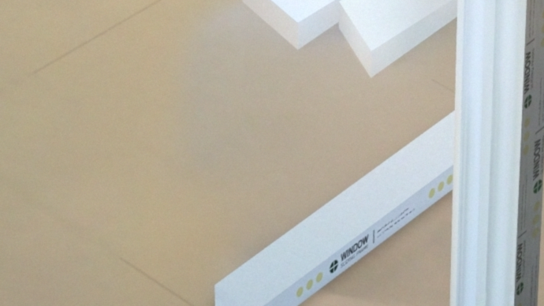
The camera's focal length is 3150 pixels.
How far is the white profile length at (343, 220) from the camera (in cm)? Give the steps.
Real span: about 9.0 cm
Edge pixels: (329, 201), (367, 253)
Span in pixels = sqrt((367 - 329)^2 + (253 - 201)^2) = 64 px
Depth = focal length * real span / span in pixels = 3150 * 9.0 / 64 = 443.0 cm
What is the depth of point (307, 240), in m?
4.312
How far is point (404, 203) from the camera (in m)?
4.386
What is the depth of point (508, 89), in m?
3.542
